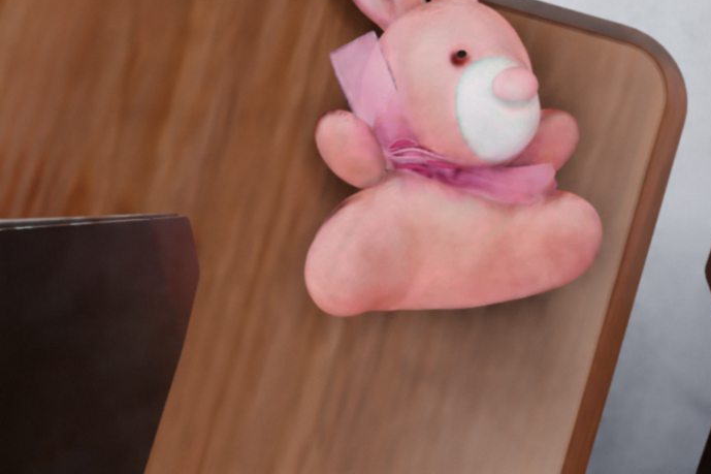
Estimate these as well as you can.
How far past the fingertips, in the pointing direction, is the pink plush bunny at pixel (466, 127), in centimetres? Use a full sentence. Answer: In the gripper's forward direction, the gap from the tips to the pink plush bunny at pixel (466, 127) measures 3.6 centimetres.
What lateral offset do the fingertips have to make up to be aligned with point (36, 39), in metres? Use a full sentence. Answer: The left/right gap between the gripper fingers and point (36, 39) measures 0.087 metres left.
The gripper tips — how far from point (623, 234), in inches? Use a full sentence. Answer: Point (623, 234) is located 2.9 inches from the end effector's fingertips.
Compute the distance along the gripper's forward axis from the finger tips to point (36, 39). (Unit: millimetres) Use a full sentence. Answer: For the fingertips to be even with point (36, 39), the arm must advance 75 millimetres.
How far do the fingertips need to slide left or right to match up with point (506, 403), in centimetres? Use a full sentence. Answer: To be in line with point (506, 403), the fingertips should slide 1.5 centimetres right.
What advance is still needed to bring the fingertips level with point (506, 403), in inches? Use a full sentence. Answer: Measured along the approach axis, the fingertips are short of point (506, 403) by 0.8 inches.
